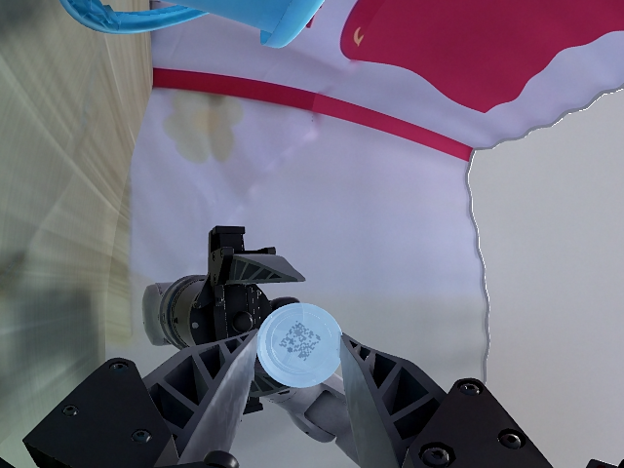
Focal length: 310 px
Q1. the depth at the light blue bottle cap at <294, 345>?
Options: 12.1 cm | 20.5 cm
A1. 12.1 cm

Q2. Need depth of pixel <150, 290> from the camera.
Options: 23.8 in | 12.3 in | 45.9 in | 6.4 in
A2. 12.3 in

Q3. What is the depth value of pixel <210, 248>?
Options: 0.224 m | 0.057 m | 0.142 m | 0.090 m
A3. 0.224 m

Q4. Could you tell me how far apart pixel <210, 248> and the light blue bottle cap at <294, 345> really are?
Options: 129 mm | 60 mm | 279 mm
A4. 129 mm

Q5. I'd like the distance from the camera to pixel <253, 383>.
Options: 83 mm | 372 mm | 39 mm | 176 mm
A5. 176 mm

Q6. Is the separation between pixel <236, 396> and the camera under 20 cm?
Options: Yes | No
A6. Yes

